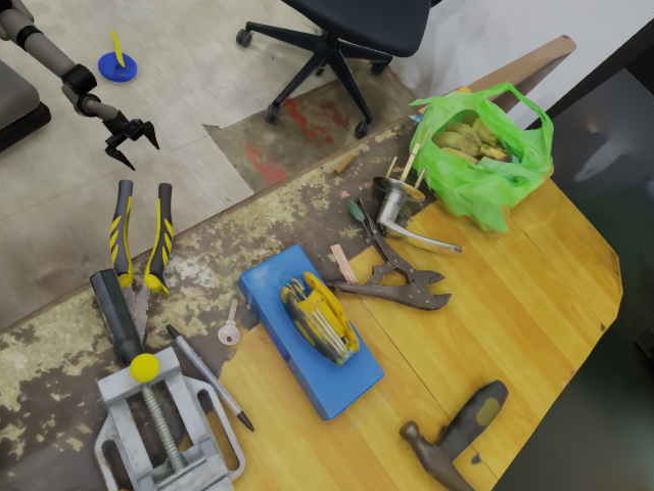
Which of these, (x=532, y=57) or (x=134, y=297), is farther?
(x=532, y=57)

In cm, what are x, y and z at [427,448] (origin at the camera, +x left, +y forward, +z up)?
(-10.4, 46.0, -21.0)

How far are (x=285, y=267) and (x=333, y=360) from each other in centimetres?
11.2

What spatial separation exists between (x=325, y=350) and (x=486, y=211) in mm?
302

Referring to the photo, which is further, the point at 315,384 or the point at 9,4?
the point at 9,4

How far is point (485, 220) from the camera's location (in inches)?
23.90

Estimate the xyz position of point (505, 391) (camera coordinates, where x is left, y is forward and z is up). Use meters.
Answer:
(-0.207, 0.522, -0.170)

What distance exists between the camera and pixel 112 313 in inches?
15.10

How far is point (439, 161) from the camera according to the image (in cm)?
57.5

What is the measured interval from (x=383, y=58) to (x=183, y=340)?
5.709 feet

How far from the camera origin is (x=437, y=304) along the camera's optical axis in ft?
1.796

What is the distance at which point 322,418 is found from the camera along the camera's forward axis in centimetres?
44.9

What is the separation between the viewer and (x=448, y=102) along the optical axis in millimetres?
604

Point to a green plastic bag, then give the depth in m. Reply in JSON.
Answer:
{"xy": [472, 193], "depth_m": 0.564}

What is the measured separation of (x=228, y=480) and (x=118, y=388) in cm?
12.2

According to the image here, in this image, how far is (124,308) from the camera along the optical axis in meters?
0.391

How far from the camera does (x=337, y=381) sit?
17.62 inches

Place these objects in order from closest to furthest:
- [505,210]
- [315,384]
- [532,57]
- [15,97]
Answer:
[315,384]
[505,210]
[532,57]
[15,97]
